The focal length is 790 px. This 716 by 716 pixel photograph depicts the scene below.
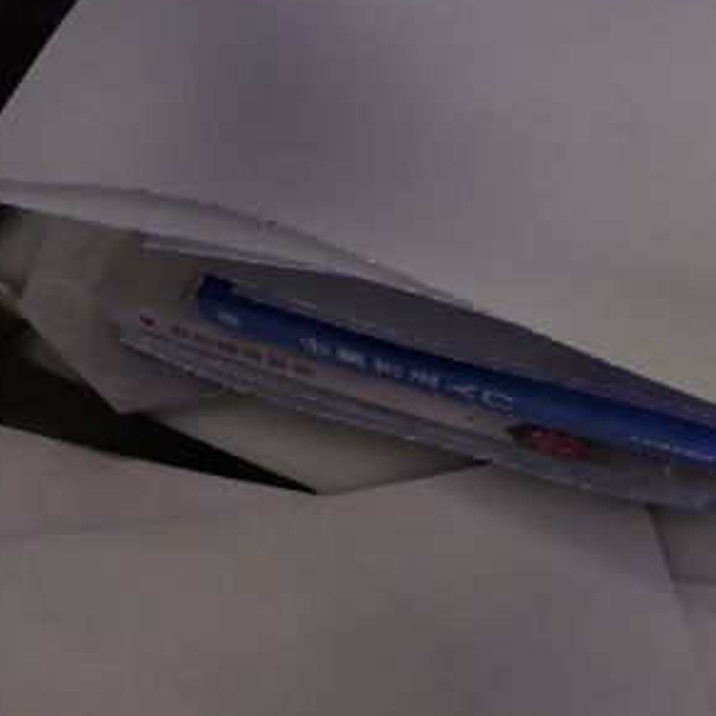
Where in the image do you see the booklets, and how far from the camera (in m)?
(690, 501), 0.291 m

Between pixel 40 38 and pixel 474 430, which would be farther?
pixel 40 38

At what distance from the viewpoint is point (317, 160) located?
27.1cm

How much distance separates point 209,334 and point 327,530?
0.094 m

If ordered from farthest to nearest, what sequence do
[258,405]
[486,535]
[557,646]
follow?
[258,405] → [486,535] → [557,646]

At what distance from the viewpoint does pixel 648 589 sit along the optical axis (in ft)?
0.946

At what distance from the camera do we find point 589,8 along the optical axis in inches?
11.42

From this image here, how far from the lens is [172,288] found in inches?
13.06

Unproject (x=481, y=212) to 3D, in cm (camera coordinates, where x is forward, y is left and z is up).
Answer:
(25.7, -4.1, 4.8)

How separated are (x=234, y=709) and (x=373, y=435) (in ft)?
0.430

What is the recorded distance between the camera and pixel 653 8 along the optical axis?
28.7cm

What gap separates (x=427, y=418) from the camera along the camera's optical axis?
1.034 feet

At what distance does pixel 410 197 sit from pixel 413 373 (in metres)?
0.063

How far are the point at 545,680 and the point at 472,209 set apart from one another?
6.88 inches

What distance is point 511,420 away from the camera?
293mm

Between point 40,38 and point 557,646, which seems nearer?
point 557,646

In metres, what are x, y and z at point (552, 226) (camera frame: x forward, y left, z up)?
(0.250, -0.064, 0.042)

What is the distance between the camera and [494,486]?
0.320 meters
